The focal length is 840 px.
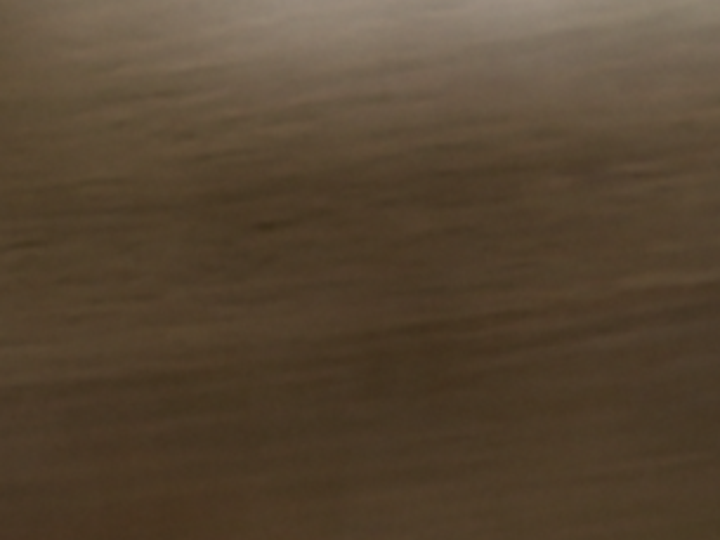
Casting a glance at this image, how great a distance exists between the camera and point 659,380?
134mm

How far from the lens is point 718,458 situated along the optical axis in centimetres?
13.4

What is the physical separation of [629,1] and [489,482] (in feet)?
0.26

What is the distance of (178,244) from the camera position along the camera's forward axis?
13.4cm

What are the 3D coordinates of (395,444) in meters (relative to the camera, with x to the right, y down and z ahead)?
(0.006, 0.028, 0.136)

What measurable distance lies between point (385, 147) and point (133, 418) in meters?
0.06

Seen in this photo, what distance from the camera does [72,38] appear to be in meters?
0.13

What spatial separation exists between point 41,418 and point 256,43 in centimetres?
6.9

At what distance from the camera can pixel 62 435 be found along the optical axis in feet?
0.45

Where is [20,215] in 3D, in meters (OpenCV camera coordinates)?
(-0.054, -0.009, 0.134)

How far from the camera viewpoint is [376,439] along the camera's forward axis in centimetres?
13.6

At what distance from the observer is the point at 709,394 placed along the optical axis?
13.4cm

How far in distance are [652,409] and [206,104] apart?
0.282 ft

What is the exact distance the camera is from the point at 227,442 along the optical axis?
0.447 ft

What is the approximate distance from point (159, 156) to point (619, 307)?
7.7 centimetres

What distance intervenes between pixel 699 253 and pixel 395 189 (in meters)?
0.05

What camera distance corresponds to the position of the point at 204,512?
0.14 metres

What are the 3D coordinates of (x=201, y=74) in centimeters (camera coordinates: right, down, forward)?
(-2.5, -3.0, 13.2)
